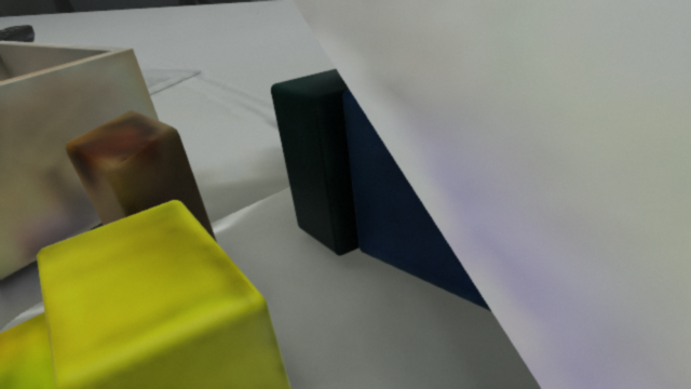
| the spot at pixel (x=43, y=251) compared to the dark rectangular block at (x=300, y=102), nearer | the spot at pixel (x=43, y=251) |
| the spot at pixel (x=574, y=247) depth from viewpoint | 0.036 m |
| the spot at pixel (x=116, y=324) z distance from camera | 0.063 m |
